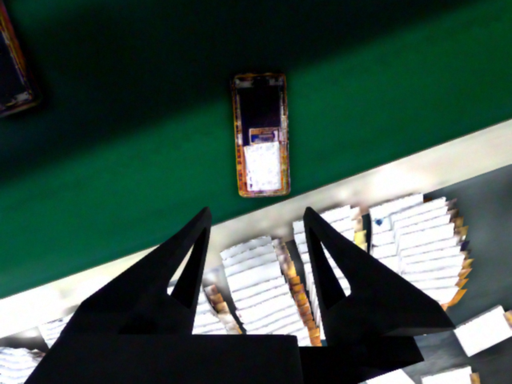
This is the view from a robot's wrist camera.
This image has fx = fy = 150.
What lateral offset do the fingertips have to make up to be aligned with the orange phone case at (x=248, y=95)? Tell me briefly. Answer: 0.009 meters left, approximately.
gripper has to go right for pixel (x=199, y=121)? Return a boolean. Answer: false
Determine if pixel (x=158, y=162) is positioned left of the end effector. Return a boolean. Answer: true
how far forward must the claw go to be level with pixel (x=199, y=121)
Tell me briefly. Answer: 0.093 meters or so.
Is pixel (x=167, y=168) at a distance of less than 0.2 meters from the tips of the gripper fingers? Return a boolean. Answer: true
